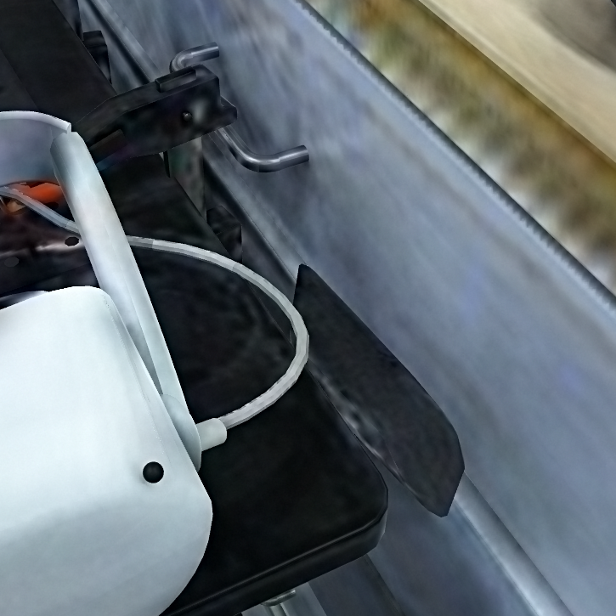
what depth is the surface at x=52, y=517 at
Answer in a sentence.

The range from the camera to the surface at x=52, y=517 is 219 mm.

Identify the one closer to the camera: the surface at x=25, y=31 or the surface at x=534, y=179. Answer in a sentence.

Measured from the camera, the closer of the surface at x=25, y=31 and the surface at x=534, y=179 is the surface at x=534, y=179.

Work out how much farther the surface at x=523, y=550 lies from the camera than the surface at x=375, y=511 does. Answer in a sentence.

Along the viewing axis, the surface at x=523, y=550 lies beyond the surface at x=375, y=511 by 78 mm.

For the log: distance between the surface at x=25, y=31 and the surface at x=52, y=517? Answer in a sentence.

Between the surface at x=25, y=31 and the surface at x=52, y=517, the distance is 374 mm.

Distance, the surface at x=534, y=179 to the surface at x=225, y=19? Answer in a sentence.

The vector from the surface at x=534, y=179 to the surface at x=225, y=19 has a length of 249 mm.

Camera distance of the surface at x=293, y=77? Answer in a sentence.

In camera coordinates, the surface at x=293, y=77 has a depth of 436 mm.

Find the depth of the surface at x=225, y=19. Answer in a sentence.

The distance from the camera to the surface at x=225, y=19 comes out to 488 mm.

